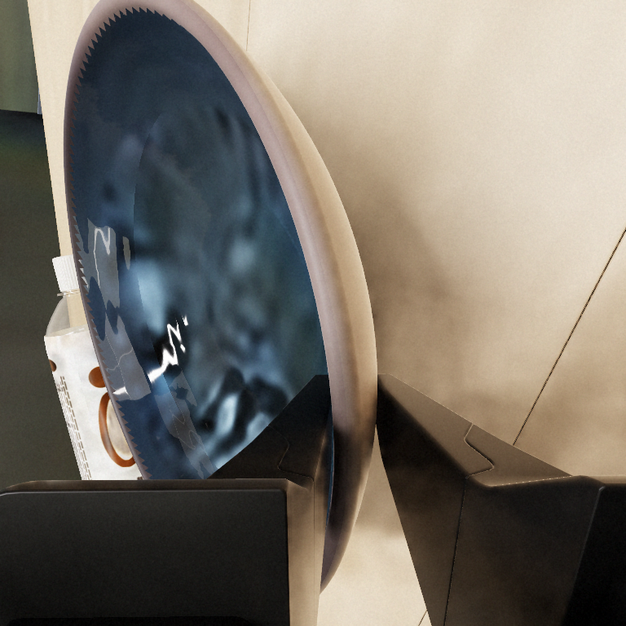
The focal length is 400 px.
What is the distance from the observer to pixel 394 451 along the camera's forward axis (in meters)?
0.088

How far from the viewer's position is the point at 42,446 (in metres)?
0.635

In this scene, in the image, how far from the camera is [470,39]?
108mm

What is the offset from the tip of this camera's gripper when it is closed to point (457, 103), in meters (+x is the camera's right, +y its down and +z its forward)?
(0.031, -0.081, 0.004)

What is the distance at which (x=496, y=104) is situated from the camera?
107 millimetres

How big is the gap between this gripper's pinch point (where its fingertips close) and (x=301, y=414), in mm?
33

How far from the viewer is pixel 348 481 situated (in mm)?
79

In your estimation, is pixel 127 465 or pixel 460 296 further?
pixel 127 465

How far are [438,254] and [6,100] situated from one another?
3.162 ft

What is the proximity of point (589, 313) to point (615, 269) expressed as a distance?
12 mm

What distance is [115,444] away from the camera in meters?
0.280

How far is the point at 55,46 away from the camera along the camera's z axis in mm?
313

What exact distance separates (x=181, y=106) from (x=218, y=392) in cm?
13.1

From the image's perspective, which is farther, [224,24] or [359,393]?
[224,24]

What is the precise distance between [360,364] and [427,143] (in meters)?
0.081

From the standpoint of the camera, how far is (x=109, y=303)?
0.740 ft

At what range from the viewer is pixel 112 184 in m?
0.196

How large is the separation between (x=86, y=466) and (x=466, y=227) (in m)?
0.293

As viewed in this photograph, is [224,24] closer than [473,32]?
No

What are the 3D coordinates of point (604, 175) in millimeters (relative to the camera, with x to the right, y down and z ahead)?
(68, -32, 95)

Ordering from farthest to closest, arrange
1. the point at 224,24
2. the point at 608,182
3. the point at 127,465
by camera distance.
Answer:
the point at 127,465
the point at 224,24
the point at 608,182

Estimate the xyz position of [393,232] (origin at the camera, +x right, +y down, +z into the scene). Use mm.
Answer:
(27, -27, 138)

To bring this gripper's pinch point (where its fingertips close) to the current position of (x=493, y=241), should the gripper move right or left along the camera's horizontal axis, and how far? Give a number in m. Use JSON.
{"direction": "right", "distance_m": 0.042}

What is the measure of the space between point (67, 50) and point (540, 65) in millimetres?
338

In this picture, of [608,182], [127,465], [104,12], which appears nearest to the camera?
[608,182]

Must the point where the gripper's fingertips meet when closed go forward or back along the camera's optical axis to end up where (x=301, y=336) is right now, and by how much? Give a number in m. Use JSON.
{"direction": "forward", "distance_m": 0.043}

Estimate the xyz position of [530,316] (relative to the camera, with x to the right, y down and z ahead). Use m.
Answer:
(0.061, 0.001, 0.113)
